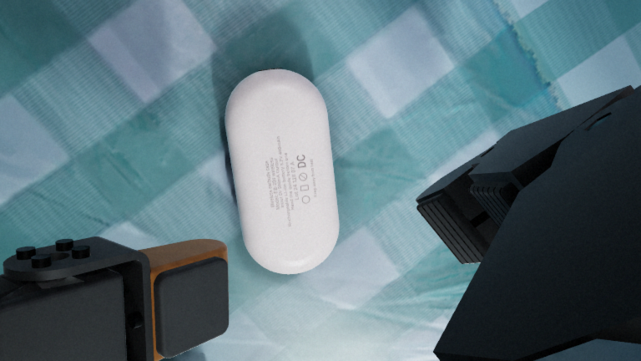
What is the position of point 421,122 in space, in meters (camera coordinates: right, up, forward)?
(0.042, 0.024, 0.205)

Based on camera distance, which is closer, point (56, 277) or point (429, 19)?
point (56, 277)

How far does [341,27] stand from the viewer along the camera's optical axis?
191 mm

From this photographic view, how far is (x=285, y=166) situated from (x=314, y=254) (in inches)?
1.38

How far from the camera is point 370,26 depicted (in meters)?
0.19

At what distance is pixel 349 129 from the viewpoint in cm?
20.0

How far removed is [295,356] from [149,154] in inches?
4.25

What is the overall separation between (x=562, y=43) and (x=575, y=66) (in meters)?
0.01

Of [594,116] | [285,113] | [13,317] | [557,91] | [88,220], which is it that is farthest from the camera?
[557,91]

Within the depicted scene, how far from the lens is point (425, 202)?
0.13 m

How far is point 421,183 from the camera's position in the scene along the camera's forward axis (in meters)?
0.21

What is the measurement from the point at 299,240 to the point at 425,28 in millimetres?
99

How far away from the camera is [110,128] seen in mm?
184

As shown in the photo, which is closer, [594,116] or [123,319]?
[594,116]

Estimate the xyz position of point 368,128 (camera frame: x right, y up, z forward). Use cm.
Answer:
(2.0, 2.2, 20.2)

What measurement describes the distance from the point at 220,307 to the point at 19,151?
10.6 centimetres

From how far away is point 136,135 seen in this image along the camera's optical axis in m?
0.19

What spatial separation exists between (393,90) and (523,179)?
0.429 ft

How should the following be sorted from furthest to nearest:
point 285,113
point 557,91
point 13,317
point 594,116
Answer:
point 557,91
point 285,113
point 13,317
point 594,116

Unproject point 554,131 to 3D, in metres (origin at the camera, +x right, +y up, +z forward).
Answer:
(0.038, 0.008, 0.079)

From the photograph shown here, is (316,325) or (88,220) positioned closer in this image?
(88,220)

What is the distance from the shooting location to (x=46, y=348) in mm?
100

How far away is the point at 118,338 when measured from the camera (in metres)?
0.11
